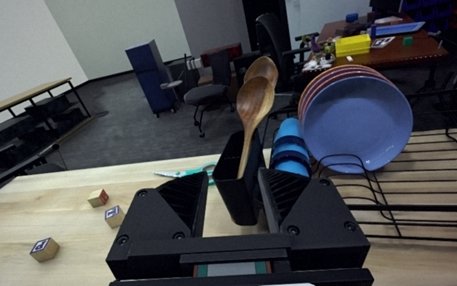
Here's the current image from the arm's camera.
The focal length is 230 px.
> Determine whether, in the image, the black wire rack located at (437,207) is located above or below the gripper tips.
below
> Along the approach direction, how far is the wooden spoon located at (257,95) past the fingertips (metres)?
0.216 m
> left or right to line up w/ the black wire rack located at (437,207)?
right
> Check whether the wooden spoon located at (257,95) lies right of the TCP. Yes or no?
yes
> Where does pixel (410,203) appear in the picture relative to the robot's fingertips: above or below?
below
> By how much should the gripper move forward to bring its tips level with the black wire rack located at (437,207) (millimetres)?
14 mm
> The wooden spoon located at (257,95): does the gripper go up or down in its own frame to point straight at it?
down
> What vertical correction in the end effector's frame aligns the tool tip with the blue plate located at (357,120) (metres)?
down 0.059 m
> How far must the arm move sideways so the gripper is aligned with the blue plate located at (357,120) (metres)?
right 0.237 m
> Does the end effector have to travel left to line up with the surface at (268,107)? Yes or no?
no
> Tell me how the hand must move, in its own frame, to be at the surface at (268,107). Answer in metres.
right 0.064 m, down 0.020 m, forward 0.185 m
